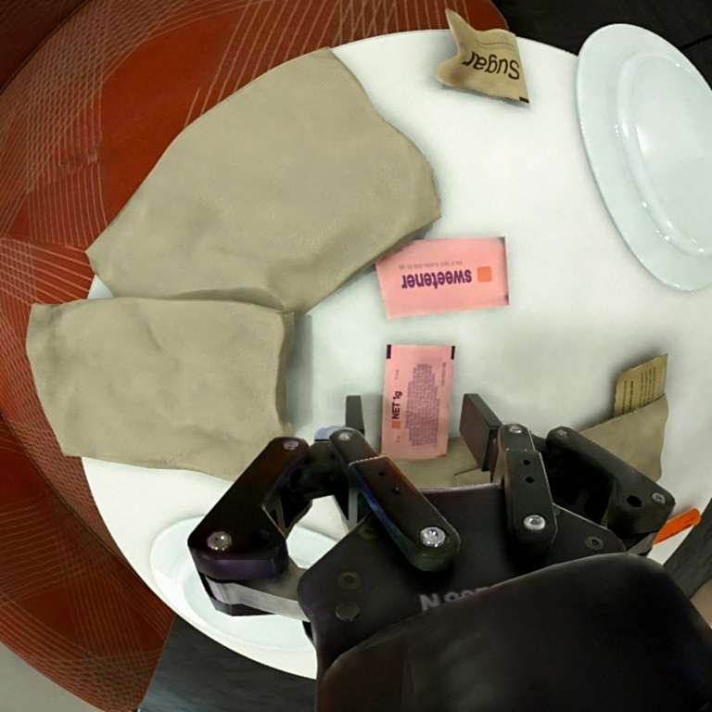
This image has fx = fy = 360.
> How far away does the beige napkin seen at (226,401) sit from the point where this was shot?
Close to 16.5 centimeters.
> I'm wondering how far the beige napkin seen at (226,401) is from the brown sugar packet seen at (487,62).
Straight line: 21.2 centimeters.
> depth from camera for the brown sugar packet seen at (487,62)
12.2 centimeters from the camera.
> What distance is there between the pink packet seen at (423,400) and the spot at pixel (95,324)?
It's about 17.7 centimeters.
